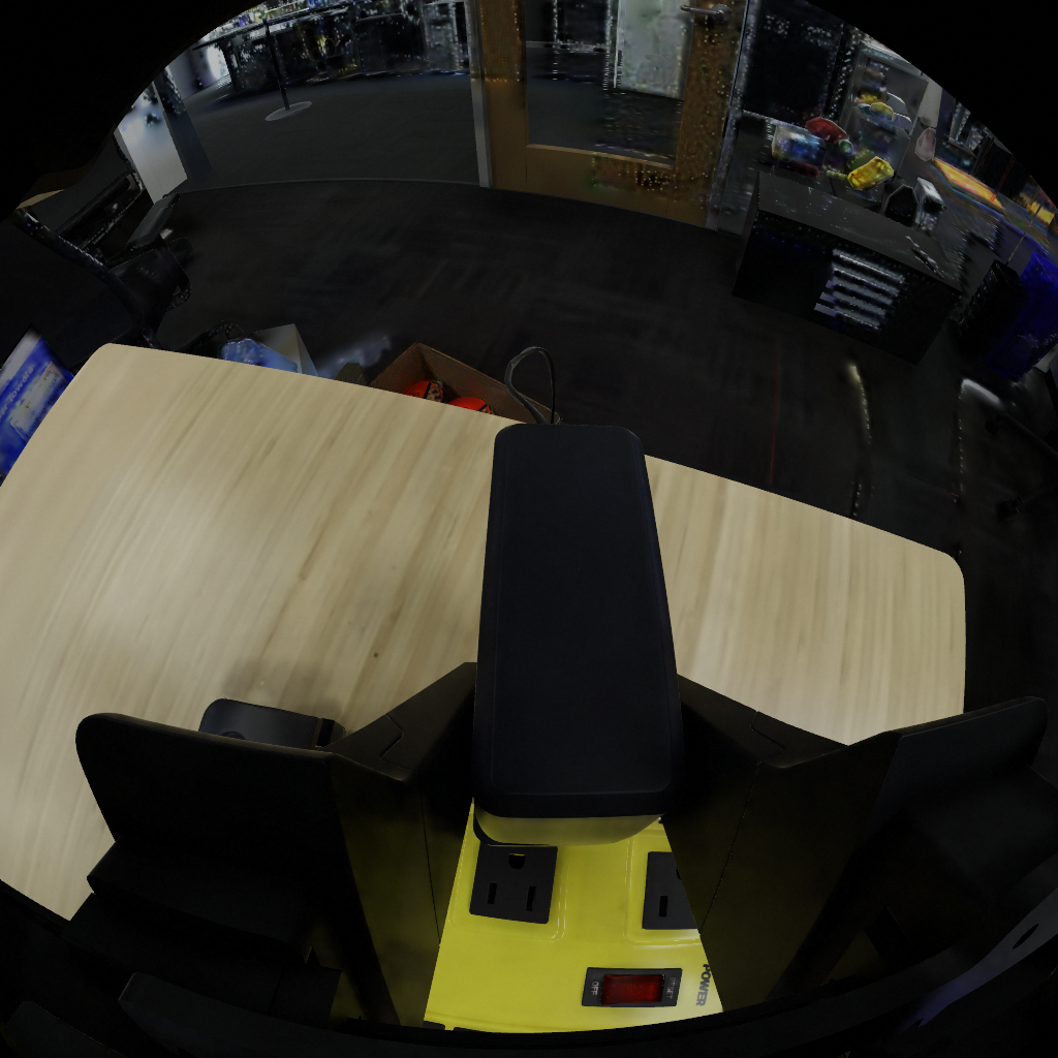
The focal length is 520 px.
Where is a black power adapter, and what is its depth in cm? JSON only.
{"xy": [543, 716], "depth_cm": 6.8}
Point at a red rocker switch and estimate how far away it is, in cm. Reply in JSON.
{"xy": [647, 988], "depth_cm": 12.3}
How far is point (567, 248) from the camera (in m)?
1.703
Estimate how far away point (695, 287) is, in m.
1.595
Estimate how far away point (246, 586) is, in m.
0.237
